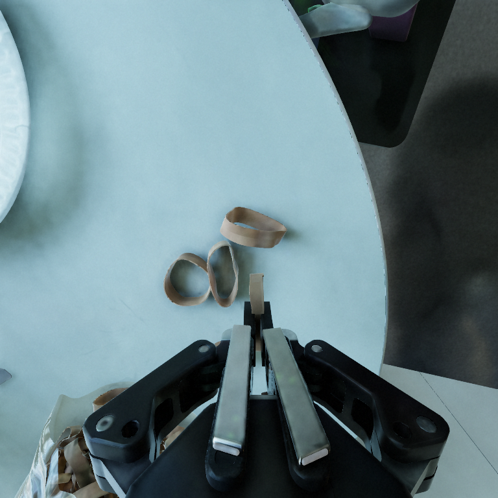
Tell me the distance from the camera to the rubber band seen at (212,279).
0.210 m
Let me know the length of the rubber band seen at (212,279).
0.056 m
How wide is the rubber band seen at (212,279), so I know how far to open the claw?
0.024 m
